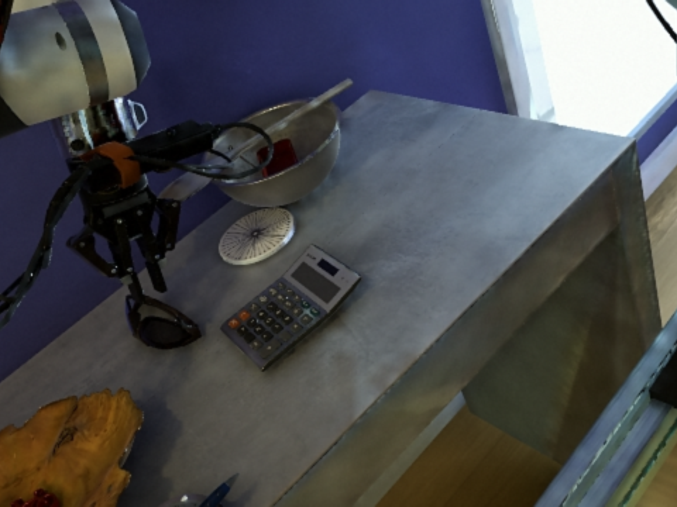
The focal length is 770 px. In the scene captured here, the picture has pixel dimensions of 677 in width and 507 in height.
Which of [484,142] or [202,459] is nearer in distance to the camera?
[202,459]

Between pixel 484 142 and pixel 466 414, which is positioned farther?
pixel 466 414

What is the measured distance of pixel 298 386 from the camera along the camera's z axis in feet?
2.461

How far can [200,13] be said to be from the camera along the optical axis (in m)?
1.001

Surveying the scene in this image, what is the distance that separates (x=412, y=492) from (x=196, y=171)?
97.3cm

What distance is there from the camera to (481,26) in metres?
1.369

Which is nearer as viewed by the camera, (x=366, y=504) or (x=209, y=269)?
(x=209, y=269)

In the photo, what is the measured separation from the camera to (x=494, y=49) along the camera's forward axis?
1.403m

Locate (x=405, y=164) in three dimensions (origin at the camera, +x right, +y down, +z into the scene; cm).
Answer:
(8.6, -11.5, 98.7)

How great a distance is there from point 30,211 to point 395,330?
476 mm

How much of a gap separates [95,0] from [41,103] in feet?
0.346

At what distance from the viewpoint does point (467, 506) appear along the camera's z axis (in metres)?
1.444

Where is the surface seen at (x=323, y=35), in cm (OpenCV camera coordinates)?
(-2.2, -32.5, 114.3)

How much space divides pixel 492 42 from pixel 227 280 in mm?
749

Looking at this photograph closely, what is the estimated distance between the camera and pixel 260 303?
850 mm

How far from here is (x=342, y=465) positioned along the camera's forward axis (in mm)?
700

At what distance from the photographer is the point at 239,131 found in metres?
1.075
